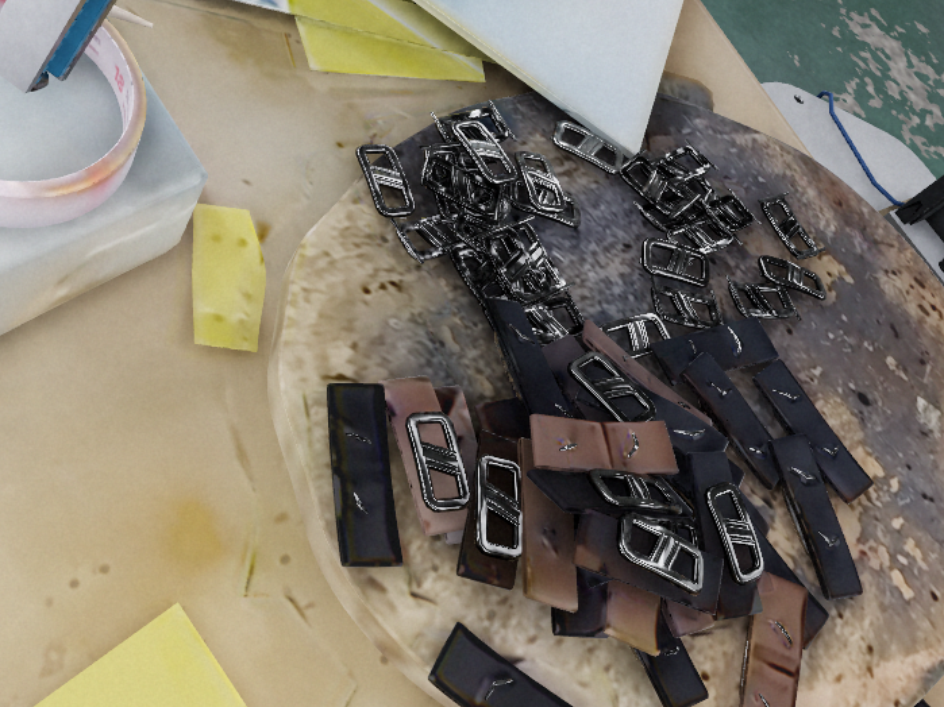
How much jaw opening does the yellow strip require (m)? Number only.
0.029
